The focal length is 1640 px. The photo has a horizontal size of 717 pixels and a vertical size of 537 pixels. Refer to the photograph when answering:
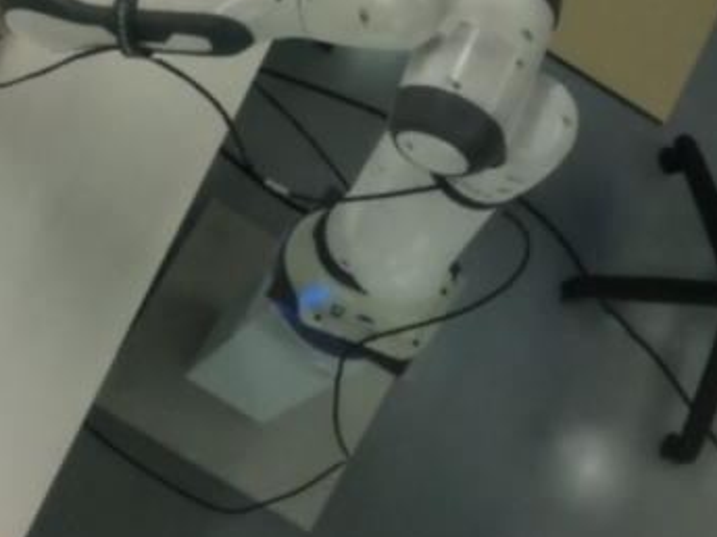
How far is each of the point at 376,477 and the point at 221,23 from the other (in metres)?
1.41

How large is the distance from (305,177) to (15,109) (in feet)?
3.13

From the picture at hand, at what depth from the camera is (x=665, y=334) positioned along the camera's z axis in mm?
2951

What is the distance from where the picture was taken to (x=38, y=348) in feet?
6.12

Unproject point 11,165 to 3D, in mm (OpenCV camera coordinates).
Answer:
(-404, -120, 1903)

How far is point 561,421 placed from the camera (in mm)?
2858

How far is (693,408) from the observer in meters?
2.83

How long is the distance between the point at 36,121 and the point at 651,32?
850mm

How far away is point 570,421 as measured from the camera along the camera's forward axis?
2862 millimetres

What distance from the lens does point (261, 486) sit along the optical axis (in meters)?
2.66

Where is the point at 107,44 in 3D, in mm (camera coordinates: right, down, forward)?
(-233, -208, 1530)

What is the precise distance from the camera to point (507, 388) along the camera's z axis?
284.2 cm

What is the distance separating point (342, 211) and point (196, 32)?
48.0 centimetres

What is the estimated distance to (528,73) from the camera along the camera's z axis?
1468 mm

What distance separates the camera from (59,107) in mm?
1934

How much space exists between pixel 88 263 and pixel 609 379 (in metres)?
1.27

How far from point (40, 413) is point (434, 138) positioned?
2.153 feet

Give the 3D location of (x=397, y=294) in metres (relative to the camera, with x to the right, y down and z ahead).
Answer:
(0.041, 0.028, 1.751)
